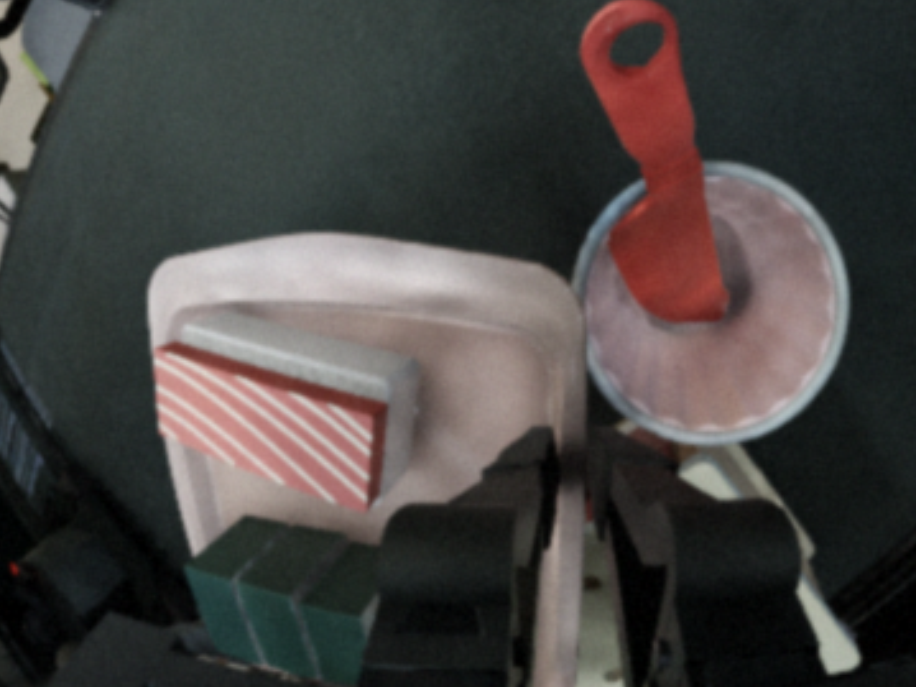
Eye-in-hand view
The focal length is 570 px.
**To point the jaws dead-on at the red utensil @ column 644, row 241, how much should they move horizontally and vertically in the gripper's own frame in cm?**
2.9 cm to the right and 4.9 cm up.

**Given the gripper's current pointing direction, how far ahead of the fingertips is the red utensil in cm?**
Approximately 6.9 cm.

